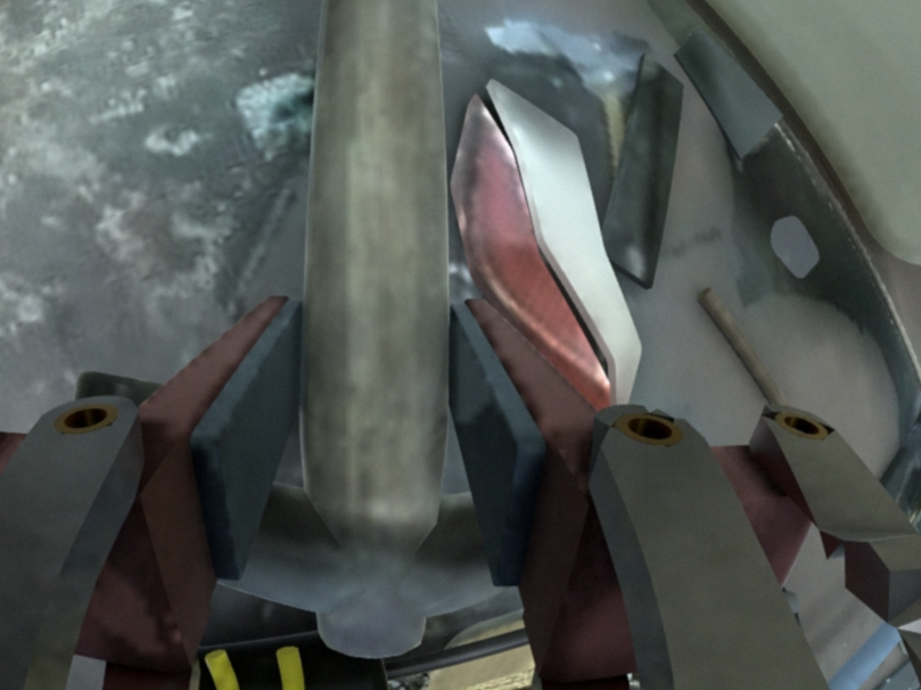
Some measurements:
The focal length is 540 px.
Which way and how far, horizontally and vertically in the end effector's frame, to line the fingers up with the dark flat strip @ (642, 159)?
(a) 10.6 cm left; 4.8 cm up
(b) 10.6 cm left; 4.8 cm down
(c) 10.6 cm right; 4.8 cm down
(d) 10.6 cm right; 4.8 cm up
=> (d)
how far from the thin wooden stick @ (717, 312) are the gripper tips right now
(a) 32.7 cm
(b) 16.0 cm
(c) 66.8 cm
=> (b)
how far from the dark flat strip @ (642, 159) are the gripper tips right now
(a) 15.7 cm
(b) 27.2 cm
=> (a)
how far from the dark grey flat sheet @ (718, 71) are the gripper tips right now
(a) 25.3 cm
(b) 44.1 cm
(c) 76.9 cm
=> (a)
